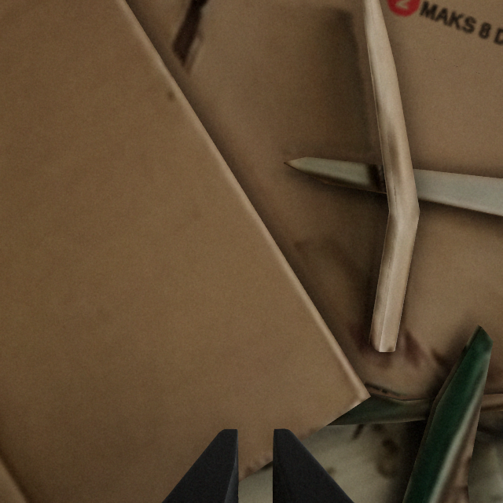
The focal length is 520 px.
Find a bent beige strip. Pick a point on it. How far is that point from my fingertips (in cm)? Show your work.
Where the fingertips would meet: at (255, 458), depth ≈ 9.5 cm
Bent beige strip: at (387, 92), depth ≈ 11.2 cm
Forward = object depth - fingertip depth = 11.2 - 9.5 = 1.7 cm
Right of the fingertips ≈ 2.9 cm
Down from the fingertips ≈ -7.3 cm
Distance = √(forward² + right² + down²) = √(1.7² + 2.9² + (-7.3)²) = 8.0 cm
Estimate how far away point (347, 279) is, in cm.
13.0
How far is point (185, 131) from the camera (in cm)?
12.4
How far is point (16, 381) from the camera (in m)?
0.128
